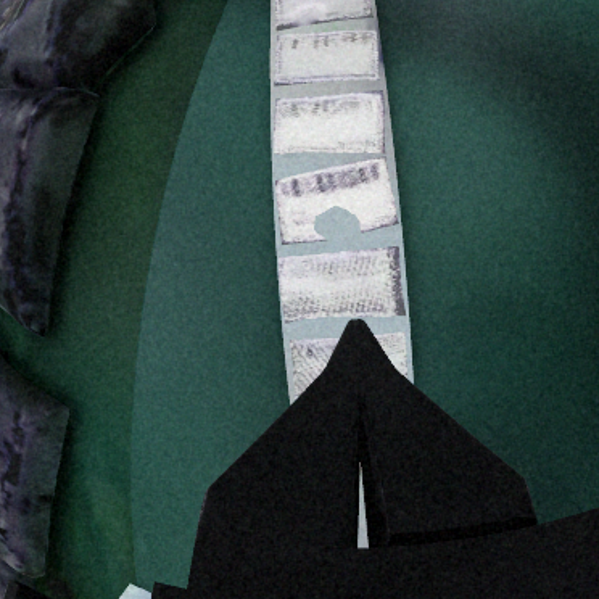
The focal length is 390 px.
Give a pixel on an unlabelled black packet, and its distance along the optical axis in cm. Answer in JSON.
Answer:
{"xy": [7, 224], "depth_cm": 20.6}

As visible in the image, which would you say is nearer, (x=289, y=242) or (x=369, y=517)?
(x=369, y=517)

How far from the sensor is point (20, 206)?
0.207m

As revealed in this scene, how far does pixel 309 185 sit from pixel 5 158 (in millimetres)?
207

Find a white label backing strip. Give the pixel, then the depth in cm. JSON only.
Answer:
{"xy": [347, 237], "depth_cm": 18.6}

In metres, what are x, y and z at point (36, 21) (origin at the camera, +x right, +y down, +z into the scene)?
(-0.198, -0.184, 0.187)

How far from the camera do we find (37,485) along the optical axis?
0.230m

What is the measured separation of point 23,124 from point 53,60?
0.048 meters

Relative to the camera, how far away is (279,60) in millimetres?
185

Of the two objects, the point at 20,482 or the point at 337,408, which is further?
the point at 20,482

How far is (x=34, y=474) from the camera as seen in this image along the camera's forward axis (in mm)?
226

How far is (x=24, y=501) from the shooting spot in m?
0.227

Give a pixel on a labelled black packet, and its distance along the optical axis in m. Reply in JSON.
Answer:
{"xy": [18, 462], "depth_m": 0.219}

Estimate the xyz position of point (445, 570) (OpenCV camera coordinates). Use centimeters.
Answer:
(1.5, 3.2, 3.6)

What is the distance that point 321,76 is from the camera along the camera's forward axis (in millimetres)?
182

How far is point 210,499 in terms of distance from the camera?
1.84 inches

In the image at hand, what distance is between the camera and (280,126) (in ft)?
0.613

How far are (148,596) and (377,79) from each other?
37.6cm

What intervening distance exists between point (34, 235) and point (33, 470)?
0.541 feet

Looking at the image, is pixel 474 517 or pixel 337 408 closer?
pixel 474 517
